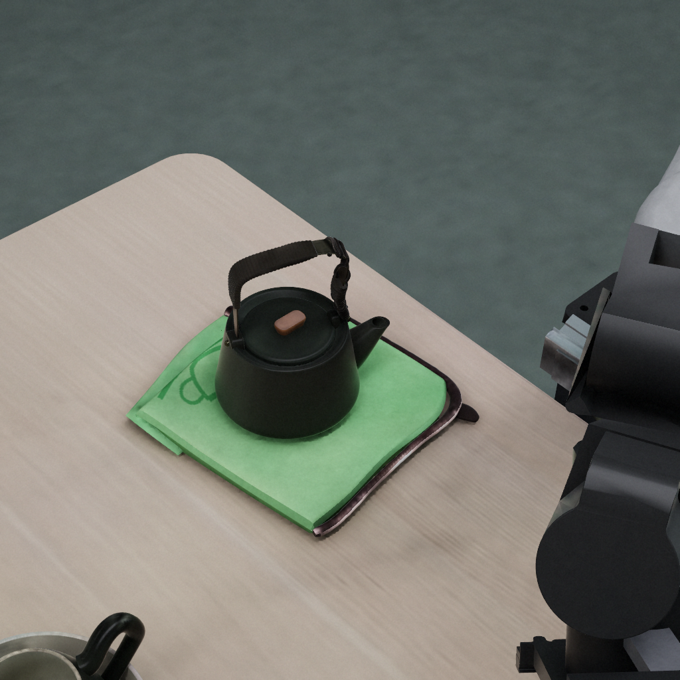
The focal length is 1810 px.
In this image, the depth of the black teapot at <313, 393> is roughly 114.5 centimetres.
Between point <193, 438> and point <661, 396>, the greater distance from the camera belongs to point <193, 438>.
The distance between the lens and point <285, 488> is 114.0 centimetres.
